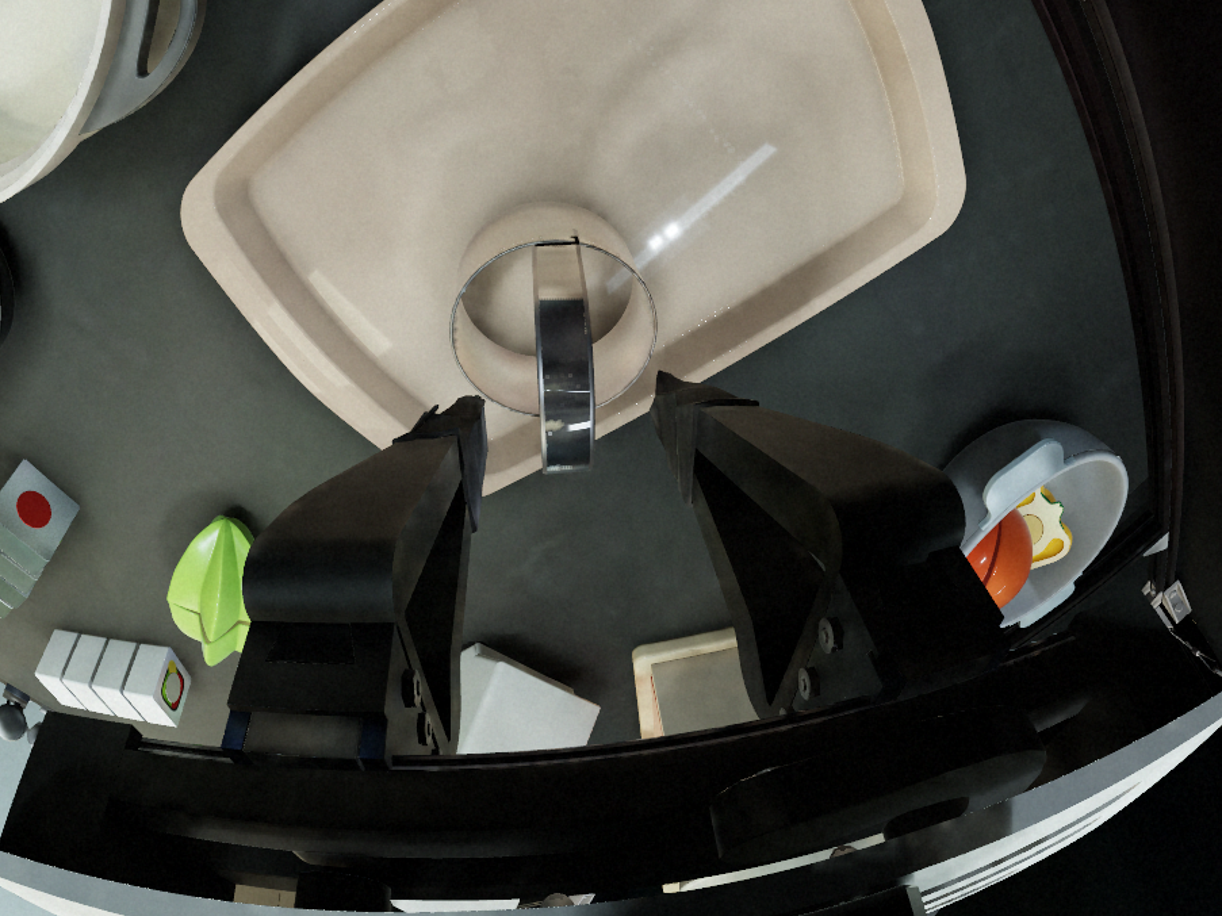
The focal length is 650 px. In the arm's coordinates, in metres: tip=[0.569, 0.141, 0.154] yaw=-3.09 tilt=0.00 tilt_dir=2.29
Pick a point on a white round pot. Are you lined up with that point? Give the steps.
White round pot: at (18, 45)
Spot straight below the gripper: (548, 286)
Gap right in the picture: about -0.162 m
Gap up in the picture: about 0.108 m
Picture right, in the arm's axes = (cos(yaw), sin(yaw)) = (cos(-3.09), sin(-3.09)) = (-0.999, -0.052)
Picture up, in the arm's axes = (-sin(yaw), cos(yaw)) = (0.052, -0.999)
Move = gap right * picture right + gap up * picture up = -0.162 * (-0.999, -0.052) + 0.108 * (0.052, -0.999) = (0.167, -0.099) m
Target = tip + move = (0.569, 0.141) + (0.167, -0.099) = (0.736, 0.042) m
Distance to move = sqrt(0.167^2 + (-0.099)^2) = 0.194 m
Lined up (within 0.02 m)? 0.194 >= 0.02, so no
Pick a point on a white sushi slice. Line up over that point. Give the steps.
White sushi slice: at (106, 678)
Spot straight below the gripper: (548, 286)
Gap right in the picture: about -0.261 m
Gap up in the picture: about -0.196 m
Picture right, in the arm's axes = (cos(yaw), sin(yaw)) = (cos(-3.09), sin(-3.09)) = (-0.999, -0.052)
Picture up, in the arm's axes = (-sin(yaw), cos(yaw)) = (0.052, -0.999)
Move = gap right * picture right + gap up * picture up = -0.261 * (-0.999, -0.052) + (-0.196) * (0.052, -0.999) = (0.251, 0.209) m
Target = tip + move = (0.569, 0.141) + (0.251, 0.209) = (0.820, 0.350) m
Distance to move = sqrt(0.251^2 + 0.209^2) = 0.327 m
Already lined up (within 0.02 m)? 0.327 >= 0.02, so no
